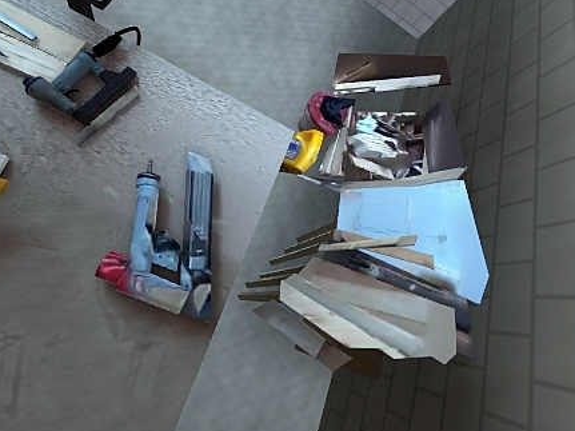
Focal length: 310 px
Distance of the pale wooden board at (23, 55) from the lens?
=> approximately 815 millimeters
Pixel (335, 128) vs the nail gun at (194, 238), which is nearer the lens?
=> the nail gun at (194, 238)
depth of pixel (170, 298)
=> approximately 759 millimeters
